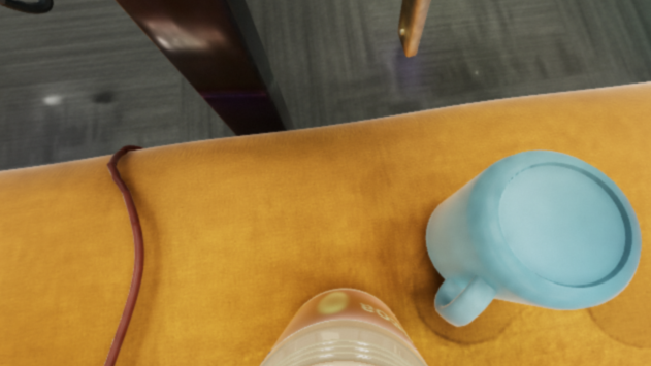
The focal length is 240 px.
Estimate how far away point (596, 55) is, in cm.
76.3
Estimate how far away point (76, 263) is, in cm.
20.6
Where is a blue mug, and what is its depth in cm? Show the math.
Position in the image: (582, 236)
Endpoints: (521, 152), (543, 308)
Apparent span = √((543 - 521)² + (308 - 152)²) = 158 px
Actual span ≈ 7.7 cm
Depth = focal length · actual span / apparent span = 240 · 7.7 / 158 = 11.7 cm
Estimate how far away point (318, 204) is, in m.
0.210
